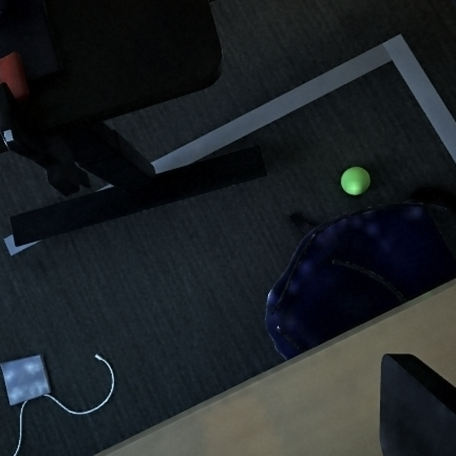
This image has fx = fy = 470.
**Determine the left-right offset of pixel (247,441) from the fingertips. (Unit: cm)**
Right by 4.0 centimetres.

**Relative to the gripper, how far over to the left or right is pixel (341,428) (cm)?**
Right by 11.8 centimetres.

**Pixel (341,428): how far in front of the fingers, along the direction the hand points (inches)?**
About 10.8 inches.

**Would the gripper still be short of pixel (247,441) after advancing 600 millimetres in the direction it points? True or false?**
False.

